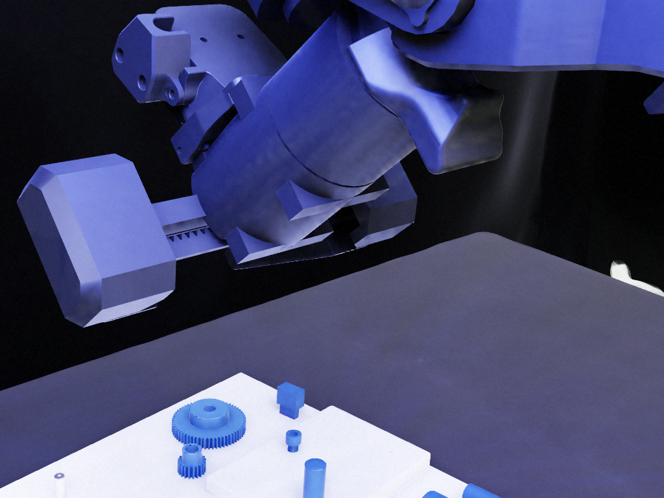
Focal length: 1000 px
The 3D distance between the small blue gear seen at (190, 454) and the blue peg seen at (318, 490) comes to 4.5in.
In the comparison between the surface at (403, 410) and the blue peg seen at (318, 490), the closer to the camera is the blue peg seen at (318, 490).
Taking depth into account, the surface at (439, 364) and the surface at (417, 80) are 26.8in apart.
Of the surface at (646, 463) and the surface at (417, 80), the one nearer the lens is the surface at (417, 80).
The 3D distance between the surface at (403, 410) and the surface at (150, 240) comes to 21.8in.
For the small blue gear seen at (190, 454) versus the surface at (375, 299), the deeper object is the surface at (375, 299).
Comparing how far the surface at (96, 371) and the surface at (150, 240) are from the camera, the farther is the surface at (96, 371).
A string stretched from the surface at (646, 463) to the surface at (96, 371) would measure 19.7in.
